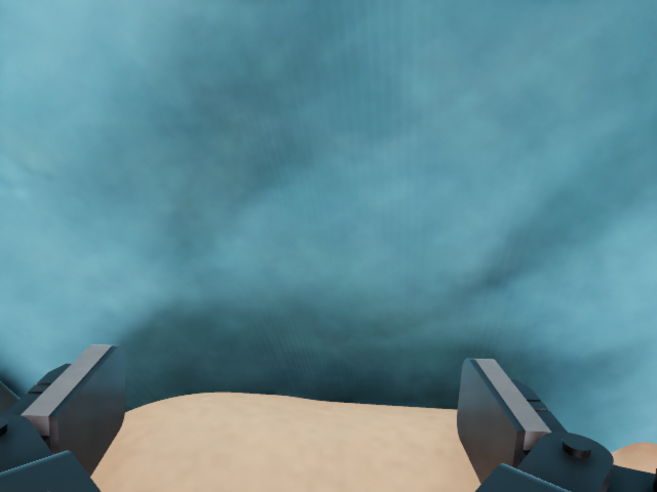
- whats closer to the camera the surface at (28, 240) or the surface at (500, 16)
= surface at (500, 16)
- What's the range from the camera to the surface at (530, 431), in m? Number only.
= 0.105
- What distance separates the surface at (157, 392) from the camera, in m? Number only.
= 0.203
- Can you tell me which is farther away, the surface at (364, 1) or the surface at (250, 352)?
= surface at (250, 352)
